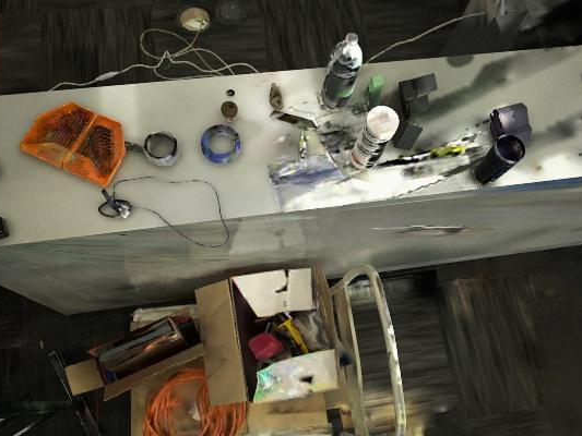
The orange case @ [64, 147] has a depth from the camera of 141cm.
The z-distance from the camera to the black cup @ [499, 157] is 137cm.
The depth at the spot at pixel [80, 408] is 208cm.
The real-world distance between the green box @ [375, 98] and the black cup @ [499, 157] is approximately 39cm.
